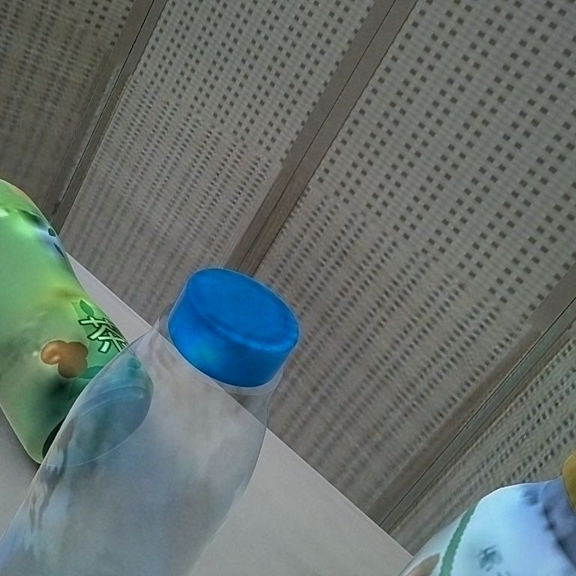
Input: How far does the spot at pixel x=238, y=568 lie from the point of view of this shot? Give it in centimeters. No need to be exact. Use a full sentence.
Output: In this image, the depth of the spot at pixel x=238, y=568 is roughly 33cm.
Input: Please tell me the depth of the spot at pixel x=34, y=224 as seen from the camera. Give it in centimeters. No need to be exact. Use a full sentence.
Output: Seen from the camera, the spot at pixel x=34, y=224 lies at a depth of 35cm.
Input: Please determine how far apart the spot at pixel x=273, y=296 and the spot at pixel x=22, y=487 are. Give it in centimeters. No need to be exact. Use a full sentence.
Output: The distance from the spot at pixel x=273, y=296 to the spot at pixel x=22, y=487 is 19cm.
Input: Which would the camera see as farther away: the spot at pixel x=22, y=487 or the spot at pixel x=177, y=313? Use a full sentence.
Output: Between the spot at pixel x=177, y=313 and the spot at pixel x=22, y=487, the one that lies farther from the camera is the spot at pixel x=22, y=487.
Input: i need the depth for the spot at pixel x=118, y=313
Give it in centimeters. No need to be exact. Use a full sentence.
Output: From the viewpoint of this photo, the spot at pixel x=118, y=313 is 45cm away.
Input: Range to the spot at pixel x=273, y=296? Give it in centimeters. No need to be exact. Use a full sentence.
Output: From the viewpoint of this photo, the spot at pixel x=273, y=296 is 19cm away.
